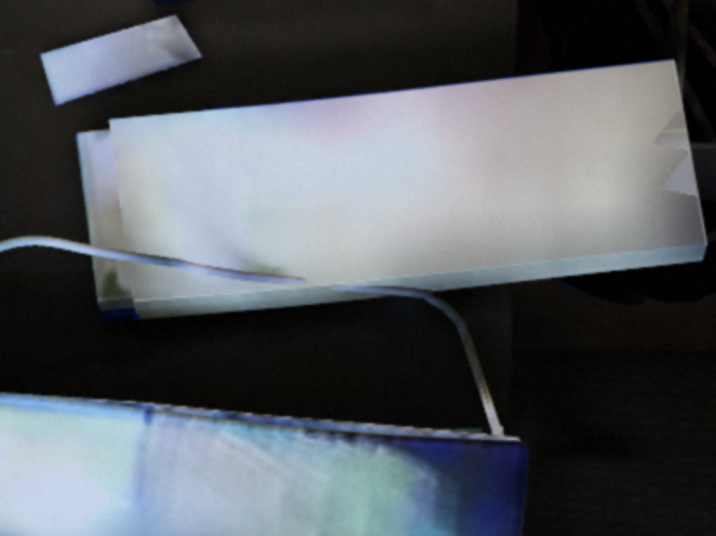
Estimate the physical length of the small paper strip from the picture. (Unit: feet) 0.2 ft
What depth does the camera see the small paper strip at? (Unit: feet) 4.0 ft
